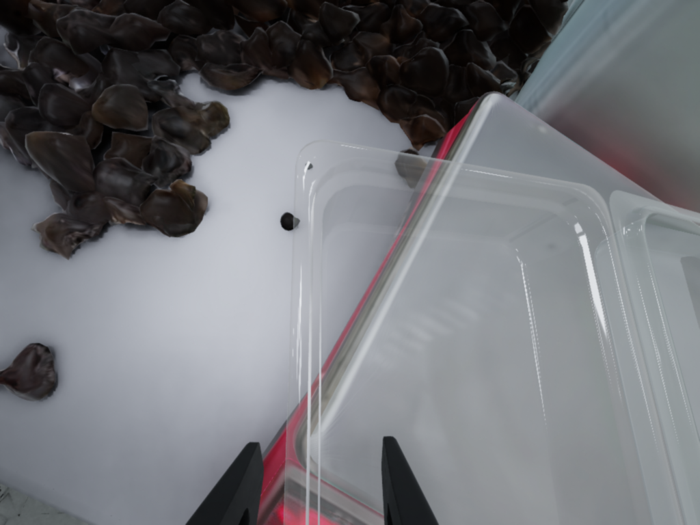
<question>gripper has to go left to reach the wood ear mushroom located at (36, 372)? Return a boolean.</question>
<answer>True</answer>
<question>fingers -> the spot at pixel (312, 70): lateral, vertical, depth?</question>
<answer>2.3 cm left / 11.5 cm up / 25.9 cm forward</answer>
<question>Measured only along the gripper's pointing direction, how far away from the fingertips is the wood ear mushroom located at (36, 372)?</question>
<answer>Approx. 8.1 cm</answer>
<question>Is the spot at pixel (209, 318) less than 7 cm away from the gripper tips or not? Return a boolean.</question>
<answer>False</answer>
<question>How much more must the gripper move forward for its fingers to be level with the spot at pixel (238, 407)?</question>
<answer>Approx. 9.2 cm</answer>
<question>Looking down from my wrist, is the spot at pixel (238, 407) off to my left? Return a boolean.</question>
<answer>True</answer>
